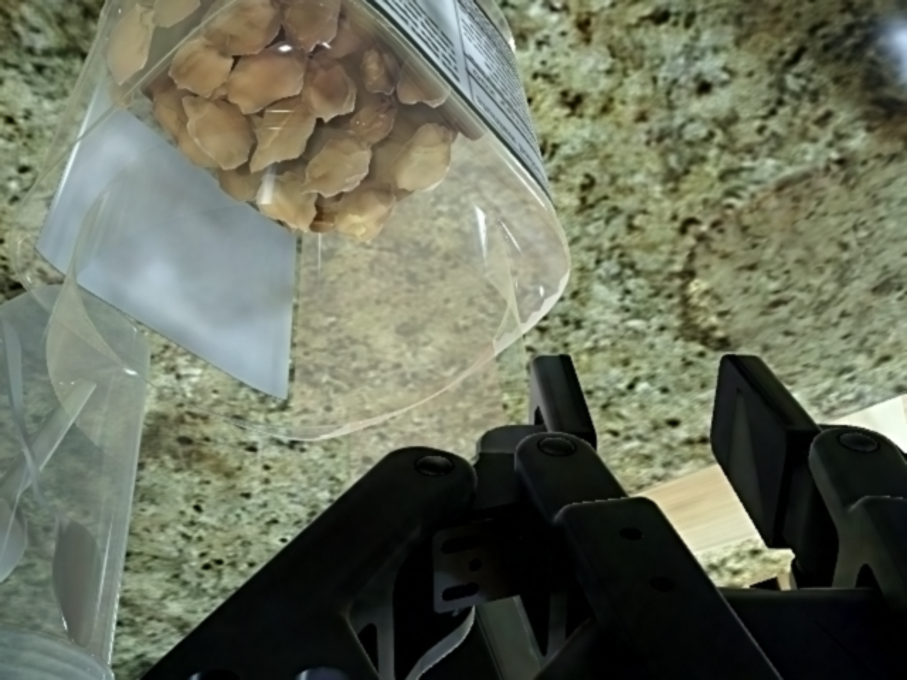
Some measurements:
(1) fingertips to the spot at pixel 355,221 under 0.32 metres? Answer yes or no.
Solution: yes
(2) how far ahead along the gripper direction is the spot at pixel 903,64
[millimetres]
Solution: 203 millimetres
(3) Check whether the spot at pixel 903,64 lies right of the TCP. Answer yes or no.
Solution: yes
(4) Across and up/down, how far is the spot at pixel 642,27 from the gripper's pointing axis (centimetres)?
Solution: right: 3.2 centimetres, then up: 7.2 centimetres
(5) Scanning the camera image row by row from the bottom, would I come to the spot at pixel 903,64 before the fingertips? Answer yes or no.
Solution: no
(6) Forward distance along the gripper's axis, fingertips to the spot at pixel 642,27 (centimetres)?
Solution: 18.4 centimetres
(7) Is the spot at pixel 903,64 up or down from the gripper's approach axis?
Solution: up
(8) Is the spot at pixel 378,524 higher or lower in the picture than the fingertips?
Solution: lower
